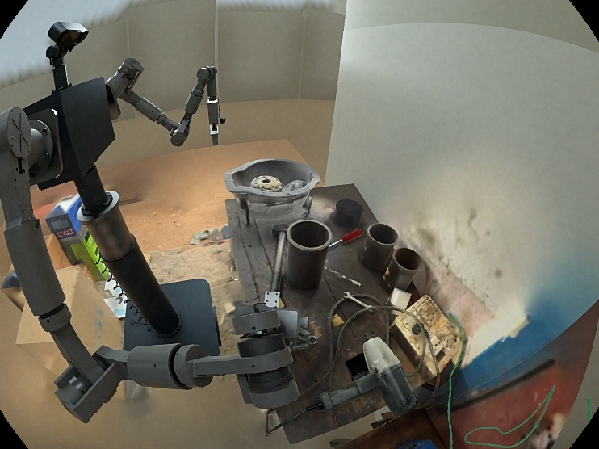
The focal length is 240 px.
Between the spot at (x=253, y=357) and the large grey metal container at (x=291, y=203), the more distant from the lens is the large grey metal container at (x=291, y=203).
Going straight from the spot at (x=90, y=399) to the large grey metal container at (x=291, y=203) covers 77.9 centimetres.
Between the dark open cylinder at (x=409, y=261) and the cylinder sleeve at (x=312, y=254), the greater distance from the camera belongs to the dark open cylinder.
Seen from the camera, the spot at (x=67, y=314) lies at a depth of 19.6 centimetres.
The distance from the camera to the spot at (x=123, y=76) exceeds that to the spot at (x=90, y=399) by 44.5 centimetres.
Of the spot at (x=81, y=266) and the spot at (x=148, y=312), the camera is farther from the spot at (x=81, y=266).
The dark open cylinder at (x=409, y=261) and the spot at (x=81, y=266) are 202.0 centimetres apart.
The distance of the spot at (x=67, y=314) from the cylinder sleeve at (x=312, y=254) is about 53.5 centimetres.
